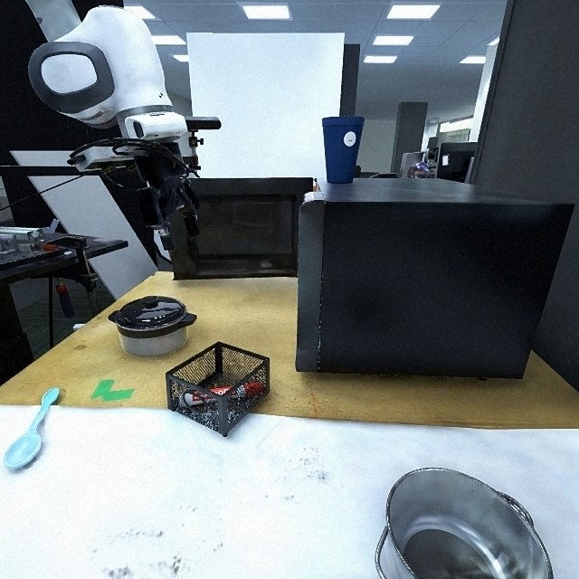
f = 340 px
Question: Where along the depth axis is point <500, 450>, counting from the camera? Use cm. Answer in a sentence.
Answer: The depth of point <500, 450> is 43.2 cm.

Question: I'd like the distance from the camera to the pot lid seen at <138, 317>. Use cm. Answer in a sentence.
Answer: The camera's distance to the pot lid seen at <138, 317> comes out to 59.4 cm.

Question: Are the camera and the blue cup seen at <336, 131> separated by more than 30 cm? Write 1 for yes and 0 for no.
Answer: 1

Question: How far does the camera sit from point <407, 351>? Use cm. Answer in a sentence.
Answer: The depth of point <407, 351> is 51.3 cm.

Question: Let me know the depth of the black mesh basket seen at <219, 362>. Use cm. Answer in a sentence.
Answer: The camera is separated from the black mesh basket seen at <219, 362> by 56.2 cm.

